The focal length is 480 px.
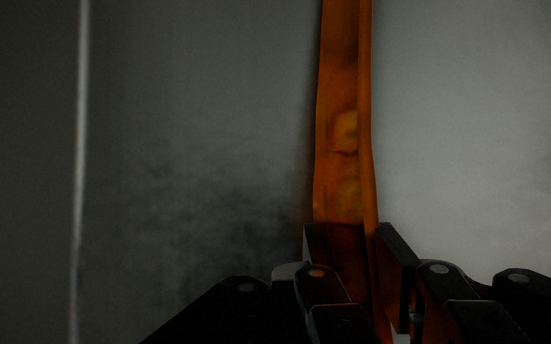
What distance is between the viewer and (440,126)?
0.683 ft

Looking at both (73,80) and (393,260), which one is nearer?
(393,260)

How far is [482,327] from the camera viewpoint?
0.304 ft

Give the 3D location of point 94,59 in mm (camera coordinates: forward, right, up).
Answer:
(204, -77, 48)

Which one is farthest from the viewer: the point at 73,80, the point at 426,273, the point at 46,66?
the point at 73,80

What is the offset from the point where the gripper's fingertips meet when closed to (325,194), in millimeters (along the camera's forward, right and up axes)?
(1, -7, 20)

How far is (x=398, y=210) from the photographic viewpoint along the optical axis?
0.667ft

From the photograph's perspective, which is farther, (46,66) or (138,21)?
(138,21)

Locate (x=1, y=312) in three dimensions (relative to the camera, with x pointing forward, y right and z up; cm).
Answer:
(14.3, -8.2, -4.2)

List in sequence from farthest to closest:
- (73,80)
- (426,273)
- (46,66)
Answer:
(73,80) > (46,66) > (426,273)

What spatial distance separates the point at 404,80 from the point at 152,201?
12.1cm

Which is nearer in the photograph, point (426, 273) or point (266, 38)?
point (426, 273)

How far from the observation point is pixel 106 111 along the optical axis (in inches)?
7.93

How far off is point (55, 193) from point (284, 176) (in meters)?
0.090

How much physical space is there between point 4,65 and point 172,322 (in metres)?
0.099

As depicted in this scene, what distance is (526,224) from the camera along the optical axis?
0.673 feet

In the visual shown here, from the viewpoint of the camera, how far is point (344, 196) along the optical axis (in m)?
0.170

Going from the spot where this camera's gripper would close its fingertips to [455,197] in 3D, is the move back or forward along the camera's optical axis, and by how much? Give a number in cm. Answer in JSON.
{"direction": "forward", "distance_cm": 3.5}

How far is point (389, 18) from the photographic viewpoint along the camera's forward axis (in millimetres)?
212

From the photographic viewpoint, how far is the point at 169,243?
7.76 inches

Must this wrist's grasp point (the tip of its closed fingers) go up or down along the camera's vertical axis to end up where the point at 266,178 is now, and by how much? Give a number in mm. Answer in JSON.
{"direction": "up", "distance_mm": 25}

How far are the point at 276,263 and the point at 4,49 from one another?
124 mm

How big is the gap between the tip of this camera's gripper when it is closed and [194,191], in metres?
0.069

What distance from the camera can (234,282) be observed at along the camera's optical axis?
119 mm

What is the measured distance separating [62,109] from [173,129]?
0.043 metres

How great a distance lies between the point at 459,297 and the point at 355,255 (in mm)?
56

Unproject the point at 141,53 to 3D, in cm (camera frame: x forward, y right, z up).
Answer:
(20.5, -5.8, 5.1)
